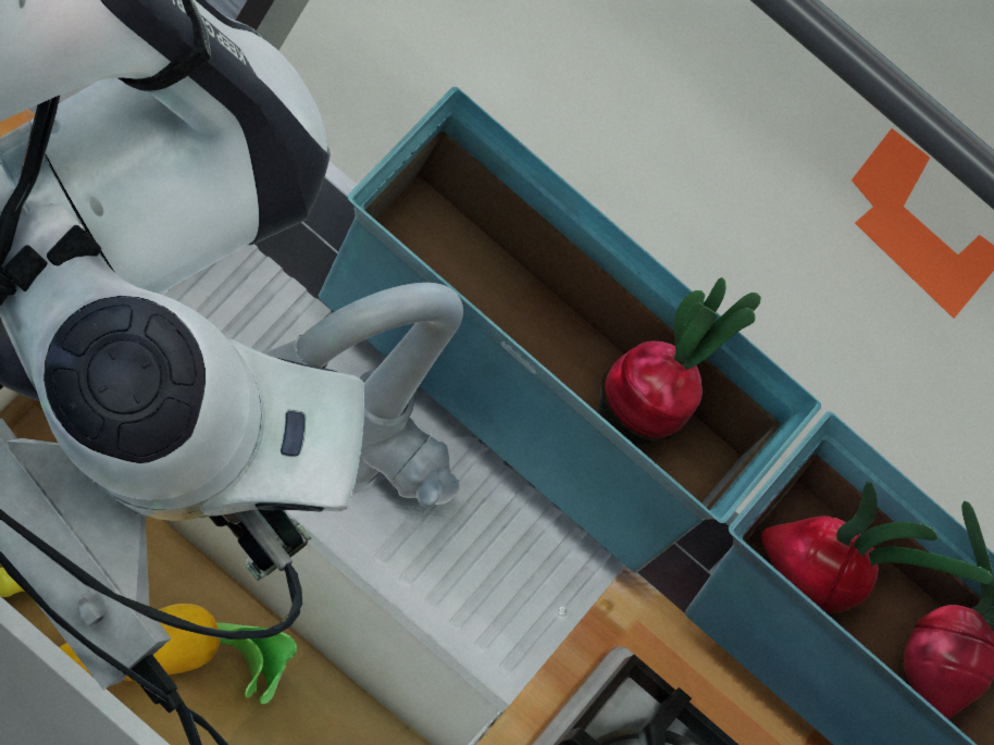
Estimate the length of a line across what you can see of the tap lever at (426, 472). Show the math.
Actual size: about 3.2 cm
Endpoints: (411, 459), (454, 496)
Size in pixels = sqrt((454 - 411)^2 + (496 - 459)^2) = 57 px
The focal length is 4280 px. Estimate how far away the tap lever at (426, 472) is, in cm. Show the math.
Distance from the camera = focal length * actual size / size in pixels = 4280 * 3.2 / 57 = 240.3 cm
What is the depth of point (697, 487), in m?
2.315
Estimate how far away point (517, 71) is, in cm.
323.4
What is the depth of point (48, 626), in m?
2.354
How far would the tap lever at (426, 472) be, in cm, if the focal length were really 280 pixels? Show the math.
Distance from the camera = focal length * actual size / size in pixels = 280 * 3.2 / 57 = 15.7 cm
